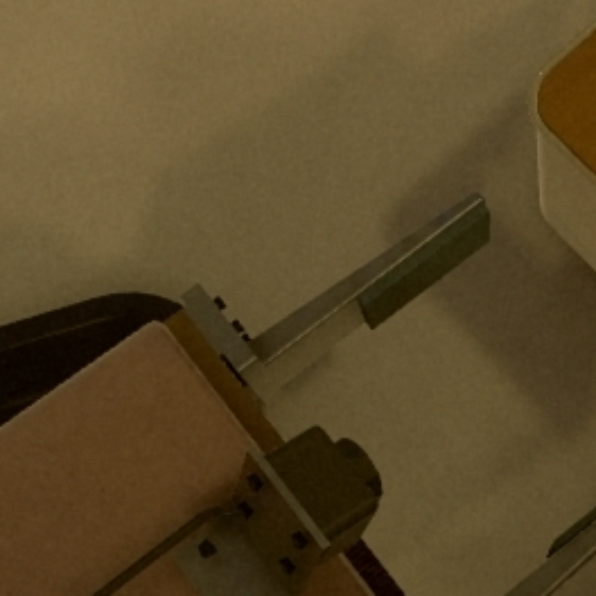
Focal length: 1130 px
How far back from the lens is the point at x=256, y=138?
17.4 inches

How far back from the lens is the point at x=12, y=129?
18.4 inches

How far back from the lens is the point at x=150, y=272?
17.2 inches

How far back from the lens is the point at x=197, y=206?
17.3 inches

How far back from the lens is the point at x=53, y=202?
17.9 inches

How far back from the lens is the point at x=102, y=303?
16.3 inches

